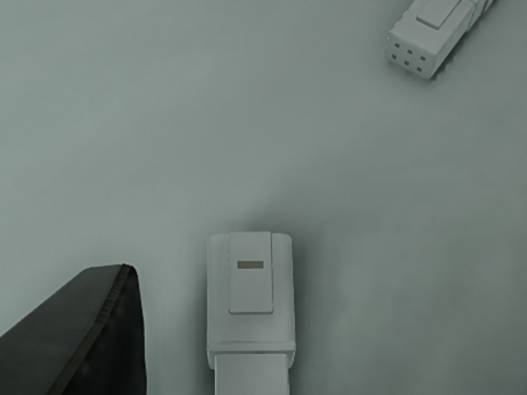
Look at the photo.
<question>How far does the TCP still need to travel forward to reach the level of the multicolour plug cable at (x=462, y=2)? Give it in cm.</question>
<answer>5.1</answer>
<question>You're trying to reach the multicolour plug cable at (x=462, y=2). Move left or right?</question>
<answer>right</answer>
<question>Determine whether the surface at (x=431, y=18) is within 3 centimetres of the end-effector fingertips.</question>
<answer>nope</answer>
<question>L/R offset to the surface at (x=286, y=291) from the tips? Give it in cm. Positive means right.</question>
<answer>-0.8</answer>
